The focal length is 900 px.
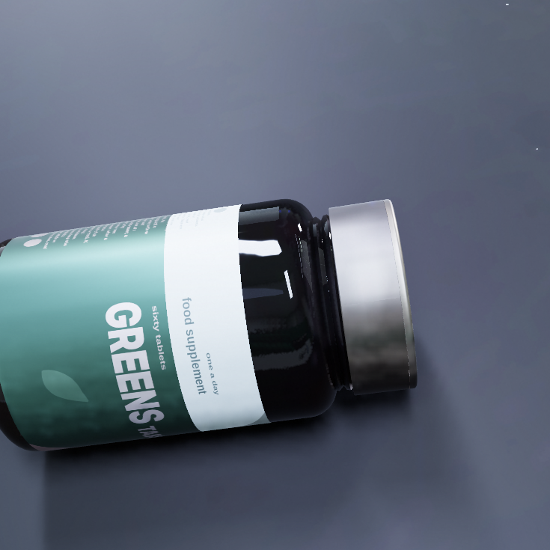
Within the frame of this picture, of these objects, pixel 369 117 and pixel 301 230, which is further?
pixel 369 117

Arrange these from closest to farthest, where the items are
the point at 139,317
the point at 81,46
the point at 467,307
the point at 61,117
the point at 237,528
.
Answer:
1. the point at 139,317
2. the point at 237,528
3. the point at 467,307
4. the point at 61,117
5. the point at 81,46

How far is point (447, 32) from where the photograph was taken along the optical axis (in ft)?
1.29

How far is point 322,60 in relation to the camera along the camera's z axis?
0.39 metres

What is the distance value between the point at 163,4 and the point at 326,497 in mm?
279

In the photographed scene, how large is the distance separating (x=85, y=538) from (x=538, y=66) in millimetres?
253

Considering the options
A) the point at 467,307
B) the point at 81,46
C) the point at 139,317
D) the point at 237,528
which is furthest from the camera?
the point at 81,46

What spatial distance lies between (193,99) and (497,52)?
13.0 centimetres

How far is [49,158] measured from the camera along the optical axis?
0.38 metres

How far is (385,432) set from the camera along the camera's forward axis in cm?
26.8

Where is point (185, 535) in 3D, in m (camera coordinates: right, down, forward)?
(-0.025, 0.074, 0.256)

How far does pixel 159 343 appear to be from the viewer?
234 mm

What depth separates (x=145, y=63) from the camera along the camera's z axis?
41.3 cm

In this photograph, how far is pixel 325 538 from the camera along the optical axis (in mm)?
249

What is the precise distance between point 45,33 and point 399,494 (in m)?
0.30

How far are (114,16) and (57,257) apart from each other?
23.3 centimetres

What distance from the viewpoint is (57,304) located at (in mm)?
238

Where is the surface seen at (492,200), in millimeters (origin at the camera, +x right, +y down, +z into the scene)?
(78, -27, 323)

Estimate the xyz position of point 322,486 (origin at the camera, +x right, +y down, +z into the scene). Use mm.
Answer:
(14, 61, 260)

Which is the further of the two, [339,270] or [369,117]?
[369,117]

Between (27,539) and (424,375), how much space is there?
0.419 ft

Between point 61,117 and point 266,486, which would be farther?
point 61,117

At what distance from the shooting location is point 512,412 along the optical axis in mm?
266
